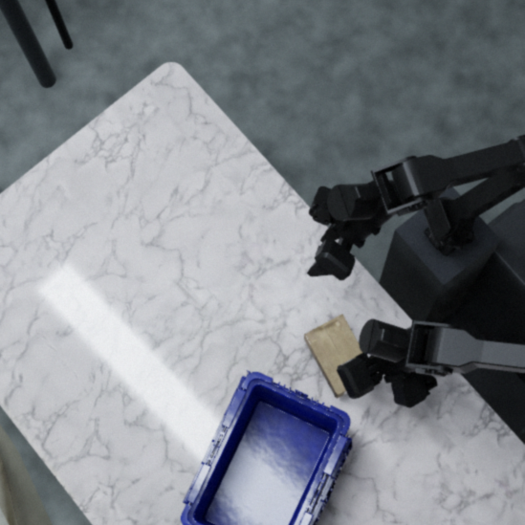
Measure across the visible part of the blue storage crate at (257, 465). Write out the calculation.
Actual size ≈ 22.3 cm
Edge pixels: (210, 444), (328, 499)
Apparent size = √((328 − 210)² + (499 − 444)²) = 130 px
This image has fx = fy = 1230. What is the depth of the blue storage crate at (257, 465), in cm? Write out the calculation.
Depth = focal length × actual size ÷ apparent size = 1230 × 22.3 ÷ 130 = 211.0 cm
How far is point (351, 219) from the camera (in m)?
1.917
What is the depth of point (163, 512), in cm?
225.3
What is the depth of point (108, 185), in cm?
242.1
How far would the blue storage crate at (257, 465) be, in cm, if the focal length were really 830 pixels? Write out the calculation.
Depth = focal length × actual size ÷ apparent size = 830 × 22.3 ÷ 130 = 142.4 cm
